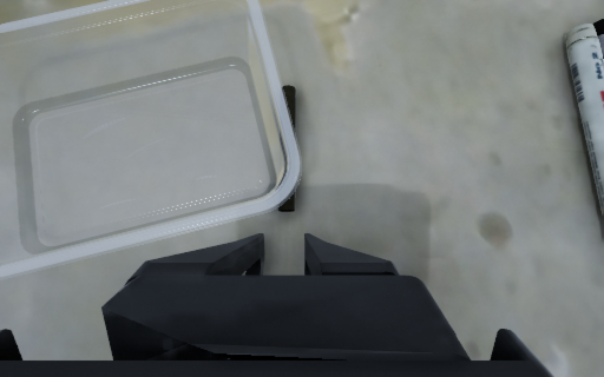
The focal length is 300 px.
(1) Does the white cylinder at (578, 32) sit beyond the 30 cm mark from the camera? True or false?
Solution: false
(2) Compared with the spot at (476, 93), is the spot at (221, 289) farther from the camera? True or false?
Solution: false
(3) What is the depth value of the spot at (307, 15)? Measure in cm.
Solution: 19.9
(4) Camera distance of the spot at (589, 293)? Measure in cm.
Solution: 16.3
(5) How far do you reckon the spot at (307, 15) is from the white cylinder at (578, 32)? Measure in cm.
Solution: 16.5
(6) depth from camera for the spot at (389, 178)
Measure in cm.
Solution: 17.7
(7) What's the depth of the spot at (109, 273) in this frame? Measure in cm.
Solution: 16.8
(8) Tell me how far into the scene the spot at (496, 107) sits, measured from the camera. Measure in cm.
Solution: 18.5
